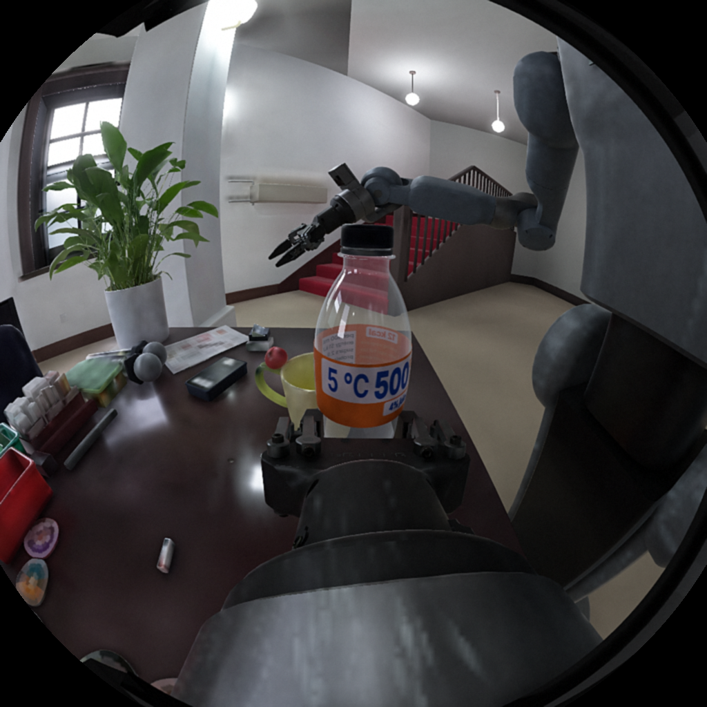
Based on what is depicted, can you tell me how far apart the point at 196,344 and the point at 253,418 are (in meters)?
0.323

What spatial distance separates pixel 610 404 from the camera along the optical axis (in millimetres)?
163

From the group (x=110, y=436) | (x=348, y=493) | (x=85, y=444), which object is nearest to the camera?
(x=348, y=493)

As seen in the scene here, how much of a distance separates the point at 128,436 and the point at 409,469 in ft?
1.418

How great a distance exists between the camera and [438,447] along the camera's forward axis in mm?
126

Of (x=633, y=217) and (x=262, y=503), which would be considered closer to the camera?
(x=633, y=217)

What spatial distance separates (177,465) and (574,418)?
44.6 centimetres

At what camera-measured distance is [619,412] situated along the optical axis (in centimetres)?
15.2

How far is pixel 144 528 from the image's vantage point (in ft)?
0.662

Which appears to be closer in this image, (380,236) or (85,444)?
(380,236)

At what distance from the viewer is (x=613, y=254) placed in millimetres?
129

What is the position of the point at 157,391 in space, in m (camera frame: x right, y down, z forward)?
(-0.354, 0.068, 0.426)

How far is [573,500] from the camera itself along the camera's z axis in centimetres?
20.0

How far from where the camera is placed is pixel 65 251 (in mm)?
471

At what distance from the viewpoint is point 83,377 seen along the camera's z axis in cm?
36.8

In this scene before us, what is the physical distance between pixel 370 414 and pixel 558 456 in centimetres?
23.0

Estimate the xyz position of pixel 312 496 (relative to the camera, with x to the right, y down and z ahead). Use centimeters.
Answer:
(-1.3, 4.4, 7.9)
